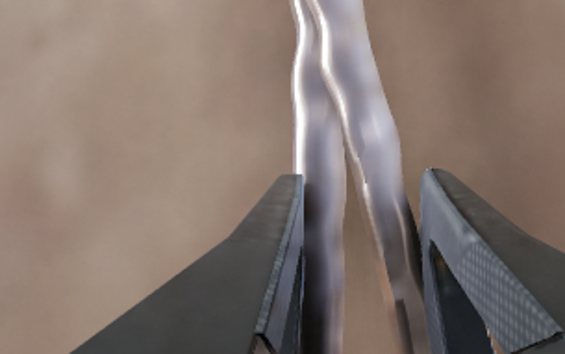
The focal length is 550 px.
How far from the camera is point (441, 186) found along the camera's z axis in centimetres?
9.8

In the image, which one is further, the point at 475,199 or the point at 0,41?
the point at 0,41

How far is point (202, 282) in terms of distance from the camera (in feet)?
0.213

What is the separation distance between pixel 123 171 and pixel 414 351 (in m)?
0.096

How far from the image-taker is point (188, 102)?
15.9 cm

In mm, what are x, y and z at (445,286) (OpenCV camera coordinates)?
(30, 20, 99)

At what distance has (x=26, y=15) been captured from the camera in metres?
0.170

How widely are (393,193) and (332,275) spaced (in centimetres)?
2.0

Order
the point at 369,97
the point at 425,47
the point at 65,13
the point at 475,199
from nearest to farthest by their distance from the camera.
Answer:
the point at 475,199, the point at 369,97, the point at 425,47, the point at 65,13

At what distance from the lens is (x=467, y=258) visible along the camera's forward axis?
78 mm

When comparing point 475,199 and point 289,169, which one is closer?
point 475,199

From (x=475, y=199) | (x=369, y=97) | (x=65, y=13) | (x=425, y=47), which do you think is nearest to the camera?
(x=475, y=199)

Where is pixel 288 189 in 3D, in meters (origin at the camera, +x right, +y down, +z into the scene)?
(0.001, 0.002, 0.100)

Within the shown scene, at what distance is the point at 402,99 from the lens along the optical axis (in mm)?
148

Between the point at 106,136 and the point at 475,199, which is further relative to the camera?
the point at 106,136

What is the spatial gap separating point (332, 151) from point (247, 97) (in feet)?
0.163

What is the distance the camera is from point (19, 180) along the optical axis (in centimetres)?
16.6

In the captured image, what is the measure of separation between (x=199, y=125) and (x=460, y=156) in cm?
7.3

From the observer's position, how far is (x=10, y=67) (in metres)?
0.169

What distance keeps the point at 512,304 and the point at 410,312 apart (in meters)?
0.047

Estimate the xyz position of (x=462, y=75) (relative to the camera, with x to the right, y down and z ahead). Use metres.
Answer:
(0.049, -0.028, 0.145)

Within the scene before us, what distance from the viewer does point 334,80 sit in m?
0.114

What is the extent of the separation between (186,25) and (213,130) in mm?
33
